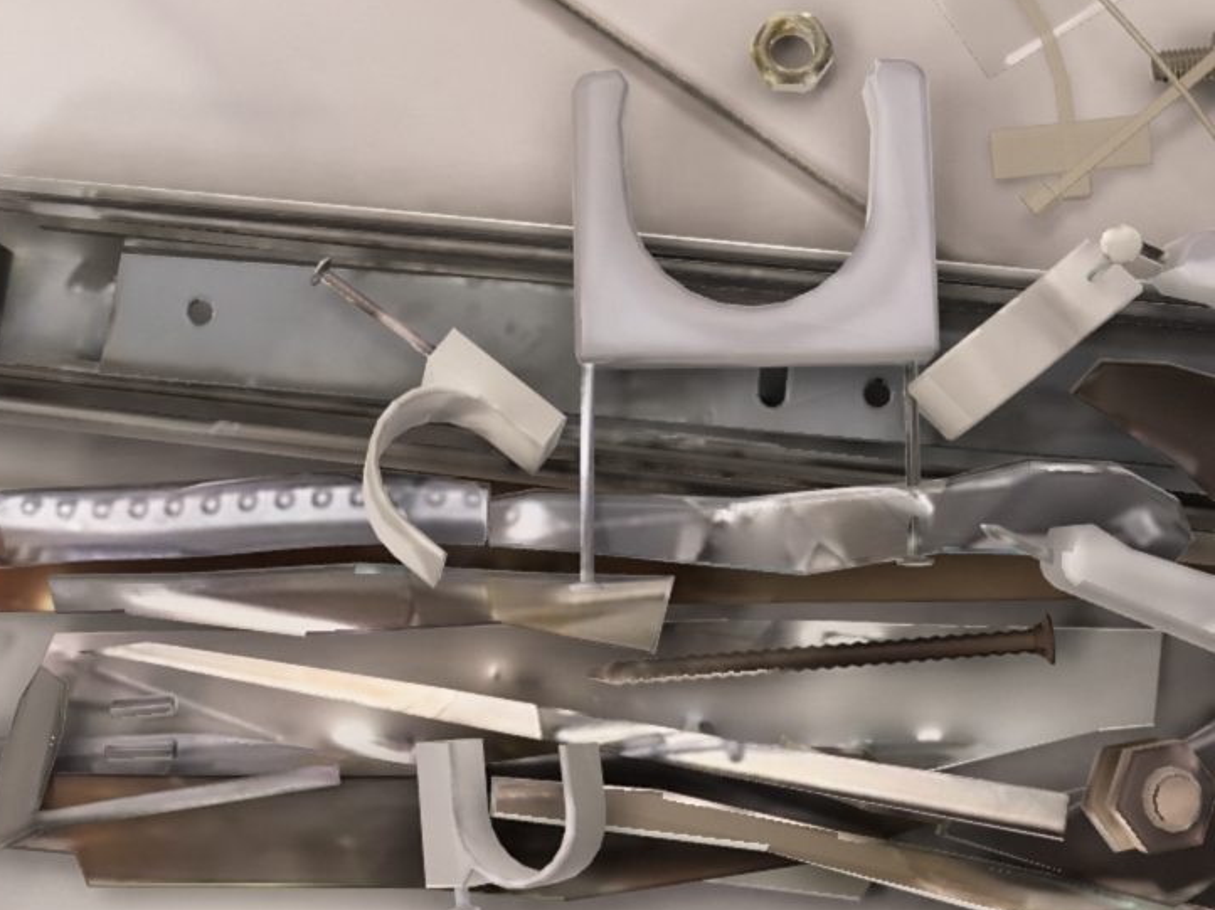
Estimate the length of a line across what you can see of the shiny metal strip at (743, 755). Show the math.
True size ≈ 15.2 cm
Endpoints: (149, 642), (1067, 817)
Size in pixels = √((1067 - 149)² + (817 - 642)²) = 935 px
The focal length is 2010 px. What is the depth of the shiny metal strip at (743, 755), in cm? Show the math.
Distance from the camera = focal length · true size / size in pixels = 2010 · 15.2 / 935 = 32.7 cm
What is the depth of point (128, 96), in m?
0.37
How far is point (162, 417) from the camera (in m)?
0.35
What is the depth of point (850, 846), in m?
0.32
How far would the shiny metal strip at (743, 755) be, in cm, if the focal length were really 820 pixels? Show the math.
Distance from the camera = focal length · true size / size in pixels = 820 · 15.2 / 935 = 13.3 cm
